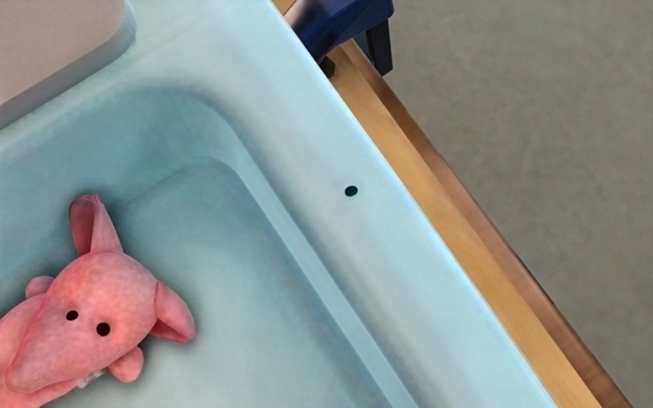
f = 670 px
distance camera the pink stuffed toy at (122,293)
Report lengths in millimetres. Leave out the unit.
201
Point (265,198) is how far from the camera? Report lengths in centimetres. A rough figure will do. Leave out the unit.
20
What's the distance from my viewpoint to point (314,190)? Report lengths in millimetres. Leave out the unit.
177
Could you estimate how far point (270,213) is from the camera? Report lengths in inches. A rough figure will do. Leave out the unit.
8
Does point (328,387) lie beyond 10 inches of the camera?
No
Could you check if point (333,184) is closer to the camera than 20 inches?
Yes
